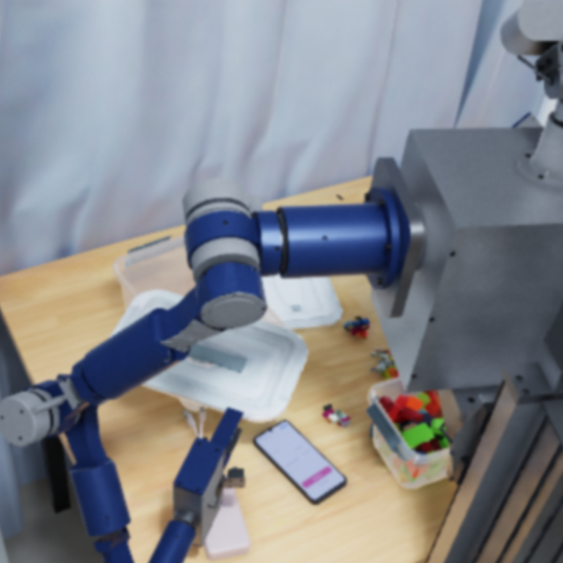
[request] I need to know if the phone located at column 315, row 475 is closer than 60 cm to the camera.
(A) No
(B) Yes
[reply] A
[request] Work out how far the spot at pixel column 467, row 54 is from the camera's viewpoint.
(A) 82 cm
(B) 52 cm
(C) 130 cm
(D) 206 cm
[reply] D
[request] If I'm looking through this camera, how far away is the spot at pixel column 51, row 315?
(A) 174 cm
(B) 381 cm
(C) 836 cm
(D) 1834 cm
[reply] A
